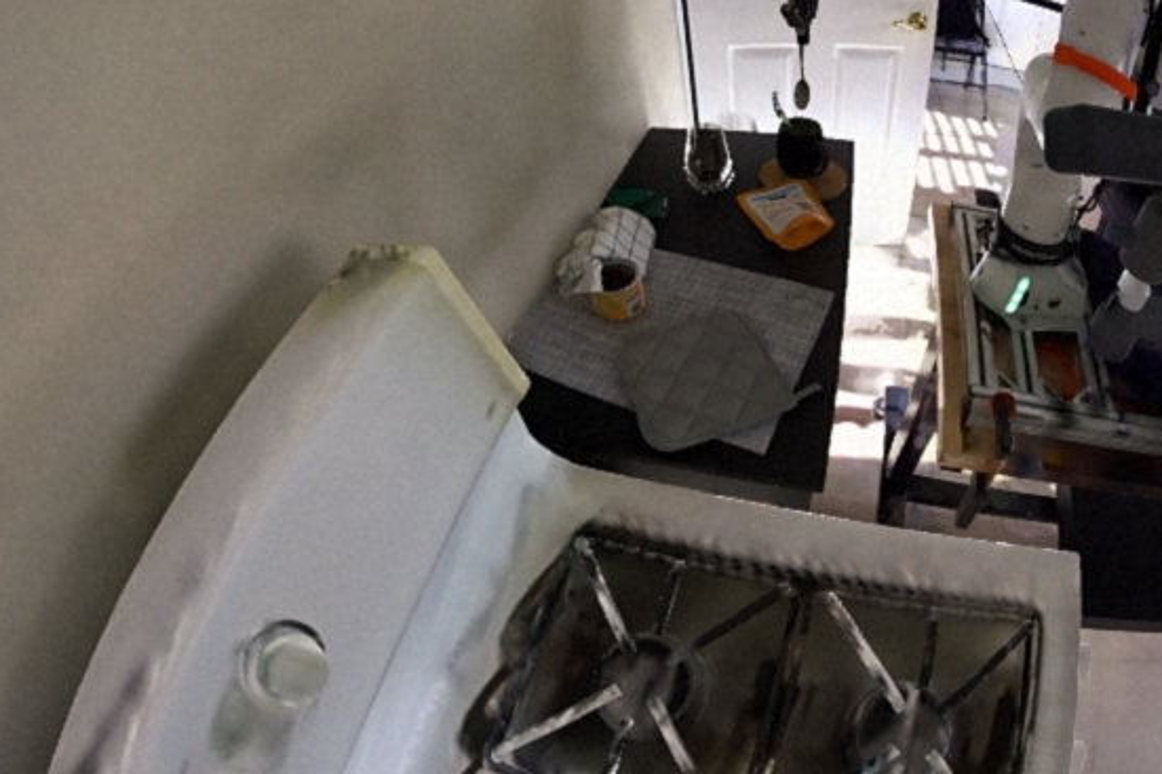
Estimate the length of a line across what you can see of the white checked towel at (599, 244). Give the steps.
True size ≈ 15.5 cm
Endpoints: (567, 246), (653, 241)
Apparent size = √((653 − 567)² + (246 − 241)²) = 86 px
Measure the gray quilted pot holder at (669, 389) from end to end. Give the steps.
True size ≈ 21.3 cm
Endpoints: (632, 403), (771, 354)
Apparent size = √((771 − 632)² + (403 − 354)²) = 147 px
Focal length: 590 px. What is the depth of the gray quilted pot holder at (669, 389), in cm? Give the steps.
Distance from the camera = focal length × true size / apparent size = 590 × 21.3 / 147 = 85.5 cm
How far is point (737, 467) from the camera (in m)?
0.740
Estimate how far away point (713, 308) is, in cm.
92.8
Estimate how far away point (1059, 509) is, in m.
1.201
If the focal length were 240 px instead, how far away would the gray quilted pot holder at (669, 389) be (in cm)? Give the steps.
Distance from the camera = focal length × true size / apparent size = 240 × 21.3 / 147 = 34.8 cm
